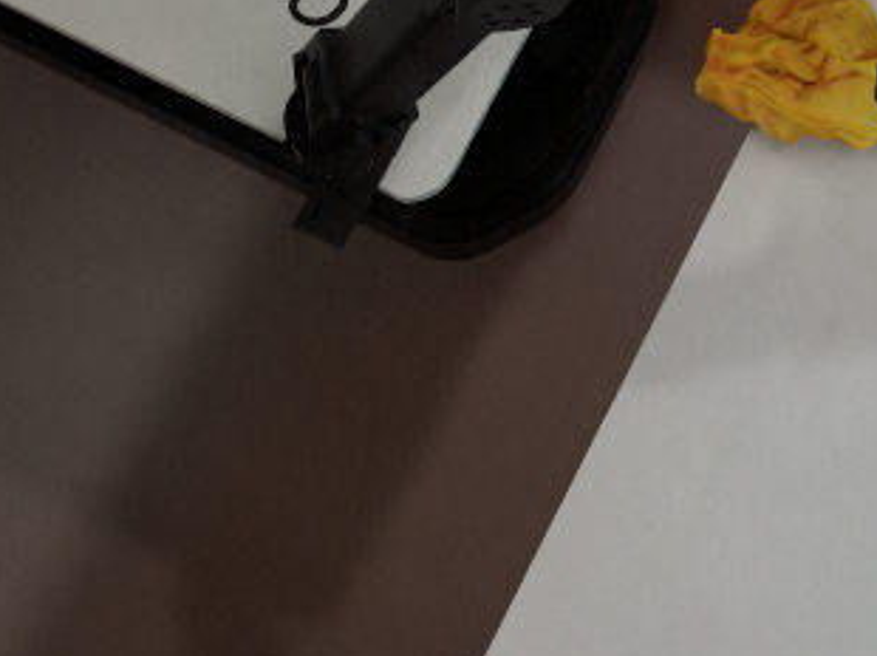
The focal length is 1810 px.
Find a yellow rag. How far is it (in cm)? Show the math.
Location: (830, 52)
Opposite edges: (785, 144), (876, 15)
Apparent span = √((876 − 785)² + (144 − 15)²) = 158 px
Real span ≈ 11.0 cm
Distance from the camera = focal length × real span / apparent span = 1810 × 11.0 / 158 = 126.0 cm
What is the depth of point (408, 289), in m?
2.017
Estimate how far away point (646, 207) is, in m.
2.037
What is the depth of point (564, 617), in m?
1.188
